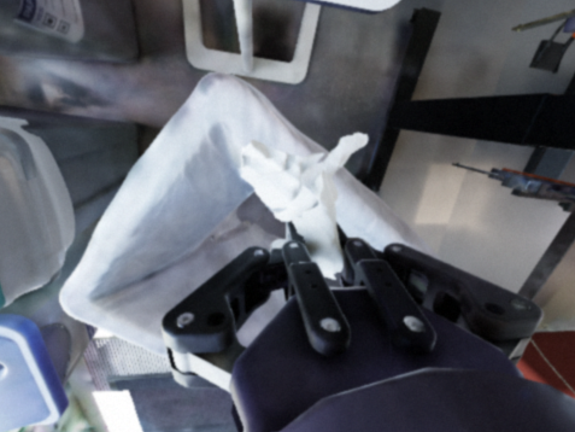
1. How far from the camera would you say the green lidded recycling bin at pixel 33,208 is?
37.2 centimeters
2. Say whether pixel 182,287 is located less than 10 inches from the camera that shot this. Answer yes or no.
no
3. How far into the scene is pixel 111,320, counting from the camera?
25.6 centimeters
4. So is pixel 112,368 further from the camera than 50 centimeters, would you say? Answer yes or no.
yes
